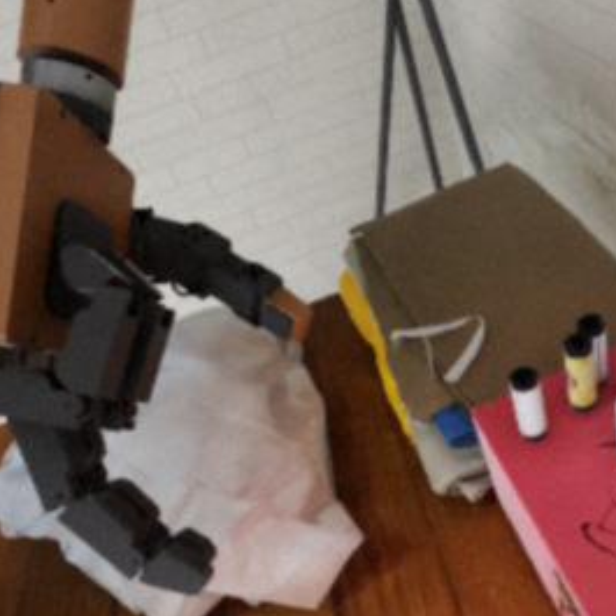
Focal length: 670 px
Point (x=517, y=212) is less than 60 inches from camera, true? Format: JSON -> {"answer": true}
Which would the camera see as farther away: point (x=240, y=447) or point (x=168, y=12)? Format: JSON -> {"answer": "point (x=168, y=12)"}
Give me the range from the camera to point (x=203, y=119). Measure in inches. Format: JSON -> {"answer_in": 61.7}
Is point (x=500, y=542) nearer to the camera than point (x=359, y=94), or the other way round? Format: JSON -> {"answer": "point (x=500, y=542)"}
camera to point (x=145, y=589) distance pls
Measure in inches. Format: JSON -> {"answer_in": 21.2}
